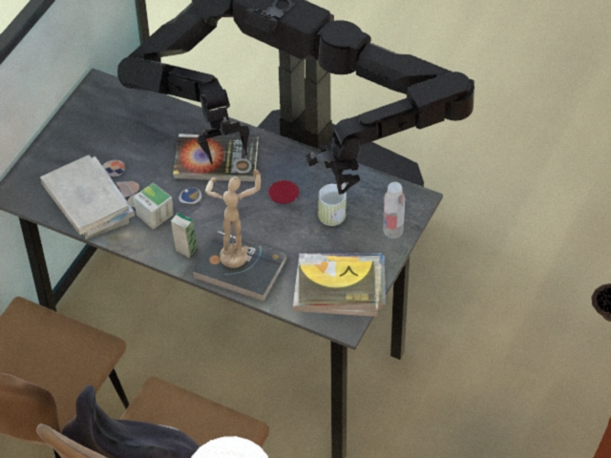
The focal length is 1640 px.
Can you tell how far the black book seen at x=246, y=281 is from the camera (meters)? Answer in JSON.
=> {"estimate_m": 4.50}
At what distance from the camera does the white book seen at x=88, y=182 appear (meters)? Answer in JSON.
=> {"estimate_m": 4.67}
Find the distance between the black book seen at x=246, y=281 and the white book seen at x=88, y=182. [meters] Answer in JSON.
=> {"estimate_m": 0.56}
Please tell me the depth of the point at x=10, y=433 as seen from the camera. [meters] Answer in JSON.
=> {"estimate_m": 4.60}
Need the farther of the point at x=41, y=281 and the point at x=99, y=449 from the camera. Answer in JSON.
=> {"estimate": "point at x=41, y=281"}
